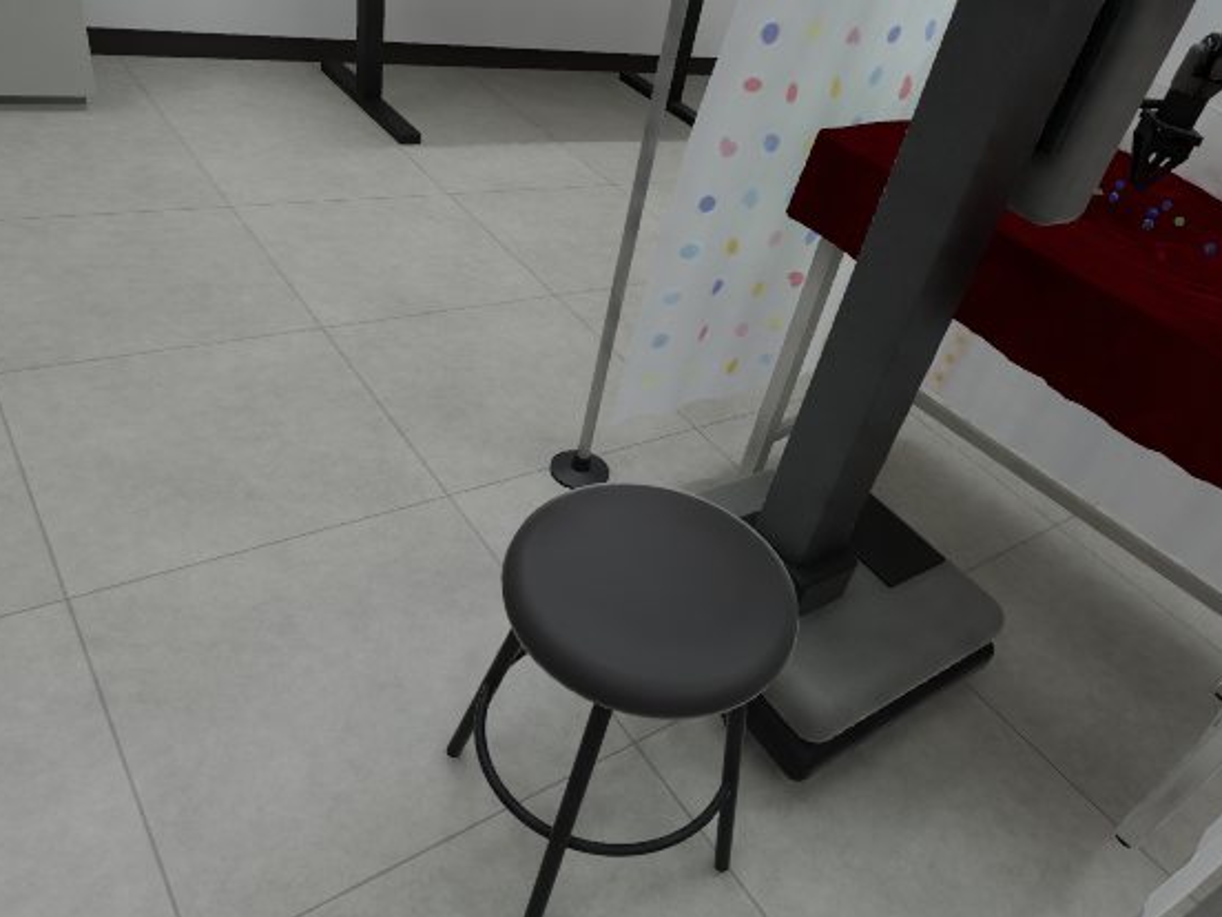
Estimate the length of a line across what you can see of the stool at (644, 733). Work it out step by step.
Real span ≈ 33.6 cm
Edge pixels: (480, 685), (741, 762)
Span in the image = √((741 - 480)² + (762 - 685)²) = 272 px
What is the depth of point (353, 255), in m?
2.255
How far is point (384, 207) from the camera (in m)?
2.499
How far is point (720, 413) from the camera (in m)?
2.091
